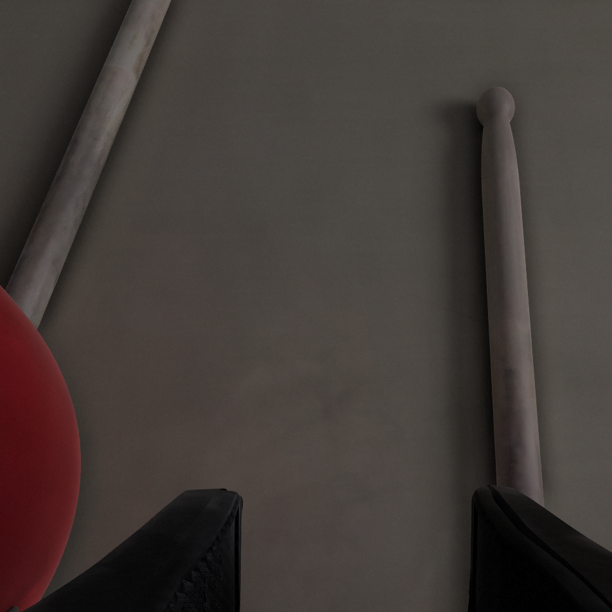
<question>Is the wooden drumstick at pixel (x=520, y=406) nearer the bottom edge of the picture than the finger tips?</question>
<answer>No.</answer>
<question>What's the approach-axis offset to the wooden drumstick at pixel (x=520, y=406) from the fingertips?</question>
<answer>The wooden drumstick at pixel (x=520, y=406): 12.6cm.</answer>
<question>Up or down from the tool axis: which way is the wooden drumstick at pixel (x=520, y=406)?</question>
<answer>Shift down.</answer>
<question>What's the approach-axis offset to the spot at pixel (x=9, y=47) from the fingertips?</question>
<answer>The spot at pixel (x=9, y=47): 21.8cm.</answer>
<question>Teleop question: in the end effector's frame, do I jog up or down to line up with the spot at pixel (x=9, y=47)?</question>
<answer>Shift up.</answer>
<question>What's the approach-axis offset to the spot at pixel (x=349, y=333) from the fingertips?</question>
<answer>The spot at pixel (x=349, y=333): 15.2cm.</answer>
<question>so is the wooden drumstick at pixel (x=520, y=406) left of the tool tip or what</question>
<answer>No</answer>
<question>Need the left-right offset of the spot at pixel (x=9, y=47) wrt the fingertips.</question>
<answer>My estimate is 13.8cm to the left.</answer>
